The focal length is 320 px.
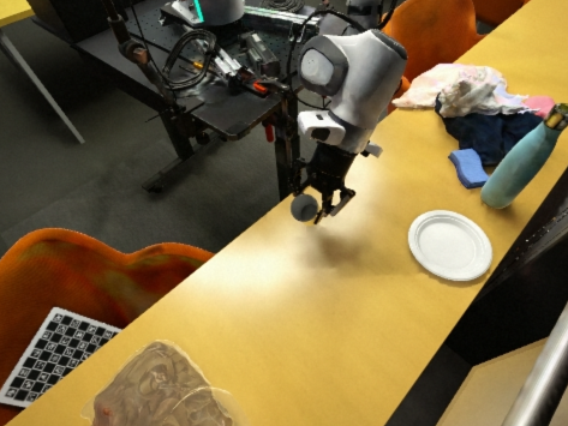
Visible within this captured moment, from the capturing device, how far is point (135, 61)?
59.9 centimetres

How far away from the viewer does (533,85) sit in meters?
1.016

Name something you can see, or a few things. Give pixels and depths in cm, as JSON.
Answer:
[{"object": "crumpled whitish cloth", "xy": [464, 90], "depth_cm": 83.9}, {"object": "light blue water bottle", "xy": [509, 183], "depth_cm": 68.2}, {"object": "white plate", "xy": [436, 235], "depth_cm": 72.5}, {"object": "metal cup", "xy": [302, 213], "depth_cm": 72.3}]

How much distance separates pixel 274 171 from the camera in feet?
6.102

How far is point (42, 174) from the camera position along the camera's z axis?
1934 mm

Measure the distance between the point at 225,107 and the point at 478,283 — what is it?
684 mm

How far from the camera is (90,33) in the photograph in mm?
987

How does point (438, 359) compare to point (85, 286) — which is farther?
point (438, 359)

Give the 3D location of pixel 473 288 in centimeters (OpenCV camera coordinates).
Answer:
(39.1, 15.6, 65.4)

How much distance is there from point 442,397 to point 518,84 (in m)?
1.109

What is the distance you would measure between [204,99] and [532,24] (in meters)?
1.325

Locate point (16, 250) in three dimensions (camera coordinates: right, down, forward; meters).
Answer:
(-0.578, 0.080, 0.699)

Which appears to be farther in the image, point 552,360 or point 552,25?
point 552,25

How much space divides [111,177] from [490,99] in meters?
1.892

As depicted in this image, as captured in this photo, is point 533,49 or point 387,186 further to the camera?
point 533,49

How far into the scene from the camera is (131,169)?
1921mm

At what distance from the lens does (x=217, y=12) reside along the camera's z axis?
84.3 centimetres

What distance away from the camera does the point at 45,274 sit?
746 mm
